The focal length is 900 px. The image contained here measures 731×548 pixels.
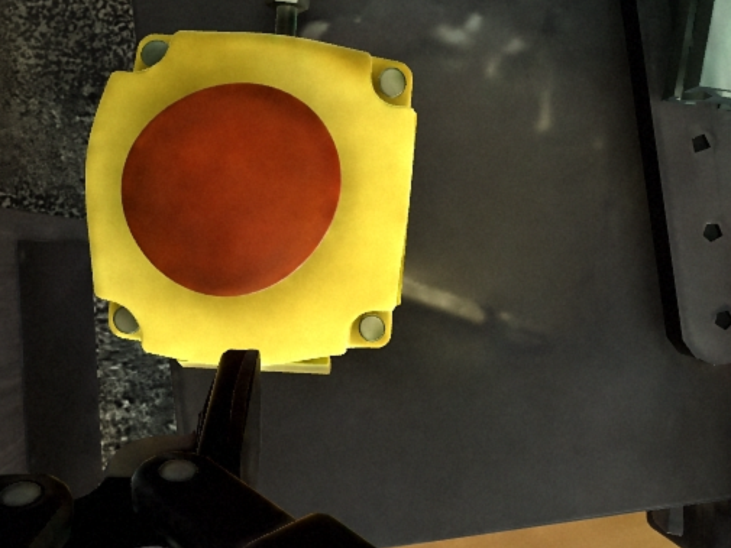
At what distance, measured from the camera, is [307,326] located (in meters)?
0.197

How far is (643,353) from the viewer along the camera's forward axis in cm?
27.5

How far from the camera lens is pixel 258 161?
6.57 inches

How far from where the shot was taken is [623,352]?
0.275 metres

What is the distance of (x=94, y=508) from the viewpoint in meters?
0.113

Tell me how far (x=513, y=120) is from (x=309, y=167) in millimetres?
119

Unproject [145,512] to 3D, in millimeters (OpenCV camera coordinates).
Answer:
(-27, 29, 108)

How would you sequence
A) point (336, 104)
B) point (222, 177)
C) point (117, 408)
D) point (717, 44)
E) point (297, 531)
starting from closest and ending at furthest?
point (297, 531) → point (222, 177) → point (336, 104) → point (717, 44) → point (117, 408)

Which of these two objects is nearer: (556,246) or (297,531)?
(297,531)

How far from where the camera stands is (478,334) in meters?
0.273

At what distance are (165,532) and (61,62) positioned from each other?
972 mm

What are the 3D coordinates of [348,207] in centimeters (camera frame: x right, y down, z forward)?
(-0.4, -1.4, 19.4)

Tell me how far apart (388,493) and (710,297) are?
0.358ft

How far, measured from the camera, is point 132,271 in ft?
0.627

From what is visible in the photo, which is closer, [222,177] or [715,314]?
[222,177]

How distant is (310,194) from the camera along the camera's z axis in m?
0.169

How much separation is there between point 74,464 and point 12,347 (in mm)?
208
